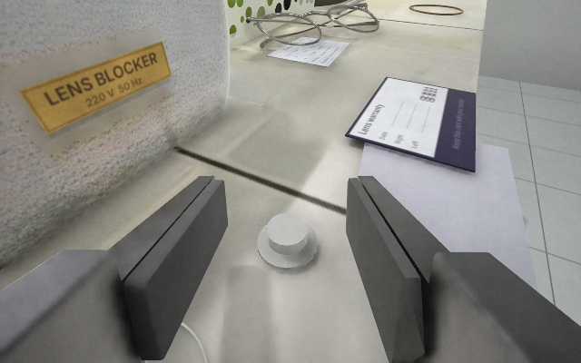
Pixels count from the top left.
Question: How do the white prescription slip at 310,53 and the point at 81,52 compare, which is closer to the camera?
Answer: the point at 81,52

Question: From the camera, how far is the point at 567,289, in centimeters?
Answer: roughly 99.5 cm

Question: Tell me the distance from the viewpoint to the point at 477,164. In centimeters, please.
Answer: roughly 12.0 cm

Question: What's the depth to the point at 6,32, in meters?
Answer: roughly 0.066 m

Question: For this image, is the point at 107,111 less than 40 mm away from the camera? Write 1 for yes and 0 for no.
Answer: 0

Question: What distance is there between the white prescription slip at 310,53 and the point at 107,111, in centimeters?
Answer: roughly 18.4 cm

